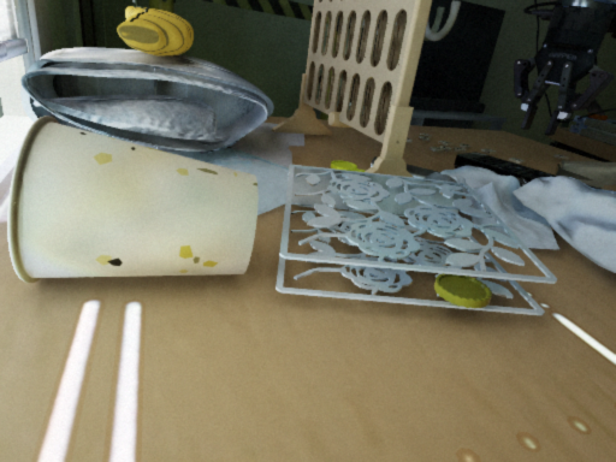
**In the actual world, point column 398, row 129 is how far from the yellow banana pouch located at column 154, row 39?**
0.269 m

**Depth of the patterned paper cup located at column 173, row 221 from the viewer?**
0.203 m

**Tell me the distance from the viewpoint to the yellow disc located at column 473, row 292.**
0.239 m

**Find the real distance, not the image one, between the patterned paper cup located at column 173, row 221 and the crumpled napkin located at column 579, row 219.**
0.345 m

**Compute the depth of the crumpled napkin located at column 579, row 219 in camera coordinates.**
0.361 m

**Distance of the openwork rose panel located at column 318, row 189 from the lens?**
0.361 m

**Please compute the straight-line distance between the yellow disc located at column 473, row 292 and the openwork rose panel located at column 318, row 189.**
0.167 m

